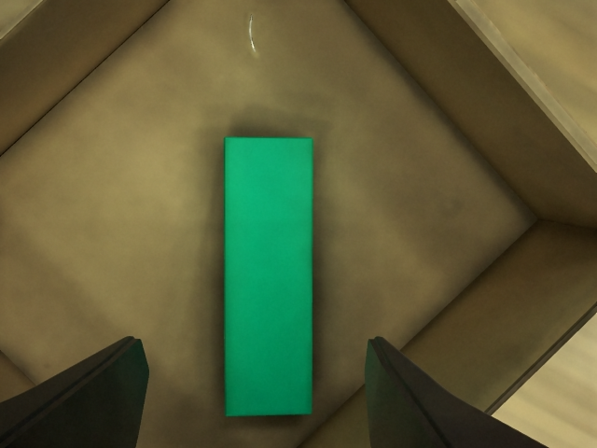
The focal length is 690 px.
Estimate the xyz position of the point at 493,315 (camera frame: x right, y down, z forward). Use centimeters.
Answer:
(6.0, 2.8, 21.1)

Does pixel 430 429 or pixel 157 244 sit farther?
pixel 157 244

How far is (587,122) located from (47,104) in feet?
0.604

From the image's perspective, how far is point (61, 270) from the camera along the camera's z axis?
0.229m

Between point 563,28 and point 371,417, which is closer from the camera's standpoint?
point 371,417

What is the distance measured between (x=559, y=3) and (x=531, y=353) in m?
0.129

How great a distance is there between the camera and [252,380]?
0.221m

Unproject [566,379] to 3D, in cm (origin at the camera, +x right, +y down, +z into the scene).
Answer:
(9.7, 5.6, 24.9)

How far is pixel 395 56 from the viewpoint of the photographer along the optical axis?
23.1 centimetres

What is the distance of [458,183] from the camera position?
0.238 meters

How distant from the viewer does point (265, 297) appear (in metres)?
0.220

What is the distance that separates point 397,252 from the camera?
23.8cm

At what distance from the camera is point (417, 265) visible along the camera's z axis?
0.239m

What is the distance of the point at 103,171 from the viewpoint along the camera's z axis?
228 mm

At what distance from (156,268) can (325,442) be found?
0.081 metres

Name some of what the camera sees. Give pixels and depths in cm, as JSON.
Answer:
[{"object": "green block", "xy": [254, 218], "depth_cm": 21.8}]

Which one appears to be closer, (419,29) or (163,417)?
(419,29)

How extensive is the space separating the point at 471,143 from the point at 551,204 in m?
0.035
